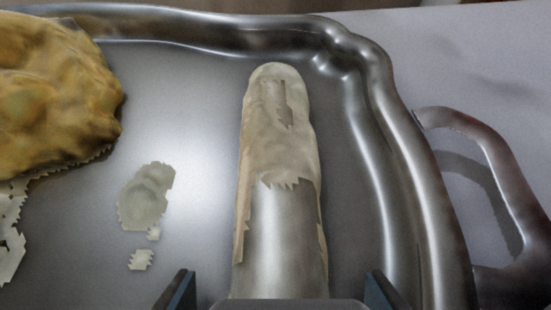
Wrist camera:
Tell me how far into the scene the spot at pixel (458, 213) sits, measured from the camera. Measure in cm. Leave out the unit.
15.8
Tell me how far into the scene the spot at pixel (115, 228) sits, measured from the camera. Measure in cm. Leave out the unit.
15.0
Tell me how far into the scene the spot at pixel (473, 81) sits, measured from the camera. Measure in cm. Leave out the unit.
22.1
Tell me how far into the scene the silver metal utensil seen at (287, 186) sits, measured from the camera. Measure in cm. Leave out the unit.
13.7
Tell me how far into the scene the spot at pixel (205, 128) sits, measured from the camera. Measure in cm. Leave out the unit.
18.9
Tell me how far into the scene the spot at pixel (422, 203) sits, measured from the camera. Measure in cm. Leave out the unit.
13.7
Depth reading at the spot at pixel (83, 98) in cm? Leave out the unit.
16.9
